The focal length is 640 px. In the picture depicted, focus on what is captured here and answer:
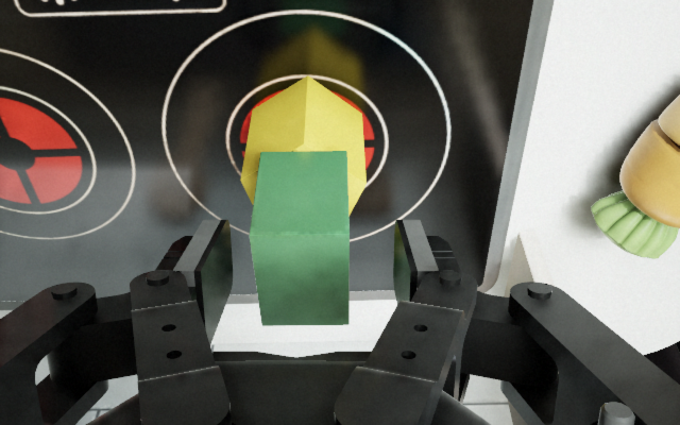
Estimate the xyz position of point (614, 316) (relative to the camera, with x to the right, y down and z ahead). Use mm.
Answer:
(137, 52, 319)

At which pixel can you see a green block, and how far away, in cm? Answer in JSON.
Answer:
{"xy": [289, 226], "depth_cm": 16.9}

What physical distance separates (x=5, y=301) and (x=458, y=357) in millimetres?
256

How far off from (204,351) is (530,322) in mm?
64

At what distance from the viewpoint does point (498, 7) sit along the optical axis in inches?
8.11

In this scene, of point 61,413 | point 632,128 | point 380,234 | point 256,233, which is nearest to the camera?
point 61,413

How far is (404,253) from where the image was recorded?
161 millimetres

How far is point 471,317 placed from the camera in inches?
5.31

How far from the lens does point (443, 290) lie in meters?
0.14

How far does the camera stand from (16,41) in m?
0.21

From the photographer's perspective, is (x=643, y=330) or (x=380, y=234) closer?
(x=380, y=234)

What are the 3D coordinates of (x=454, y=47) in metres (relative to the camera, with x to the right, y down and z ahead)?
(0.038, -0.056, 0.215)

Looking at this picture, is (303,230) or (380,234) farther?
(380,234)

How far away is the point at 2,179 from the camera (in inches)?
9.92

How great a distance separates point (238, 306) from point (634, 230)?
18.0 centimetres

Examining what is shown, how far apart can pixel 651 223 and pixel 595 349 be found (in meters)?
0.14

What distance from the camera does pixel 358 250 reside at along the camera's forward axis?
0.28m

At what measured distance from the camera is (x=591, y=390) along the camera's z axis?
0.359ft
